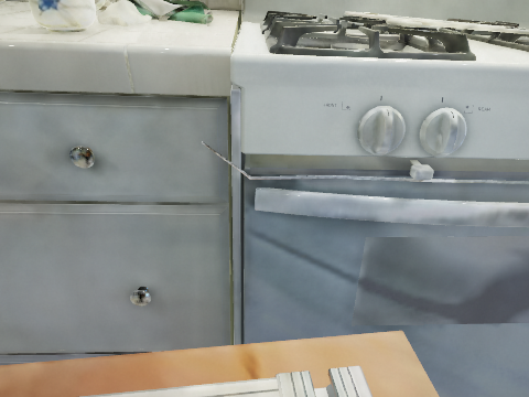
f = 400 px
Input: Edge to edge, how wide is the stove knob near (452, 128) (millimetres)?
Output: 54 millimeters
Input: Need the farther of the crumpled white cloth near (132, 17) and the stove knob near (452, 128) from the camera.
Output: The crumpled white cloth
